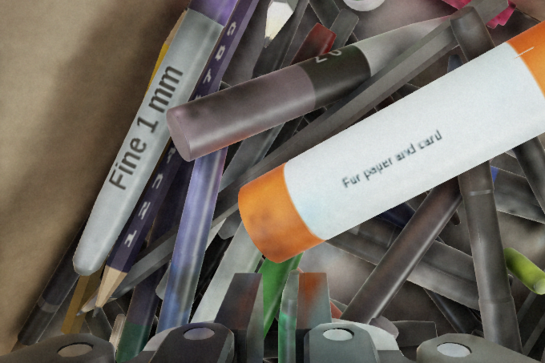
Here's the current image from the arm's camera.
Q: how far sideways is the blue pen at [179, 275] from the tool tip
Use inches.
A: 1.2 left
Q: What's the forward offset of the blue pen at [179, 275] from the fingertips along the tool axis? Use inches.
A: 0.8
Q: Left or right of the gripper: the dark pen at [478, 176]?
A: right
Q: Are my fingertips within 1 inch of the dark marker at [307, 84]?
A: no
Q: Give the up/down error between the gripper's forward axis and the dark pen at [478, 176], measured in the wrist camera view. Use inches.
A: 1.3 up
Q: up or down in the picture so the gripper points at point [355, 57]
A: up
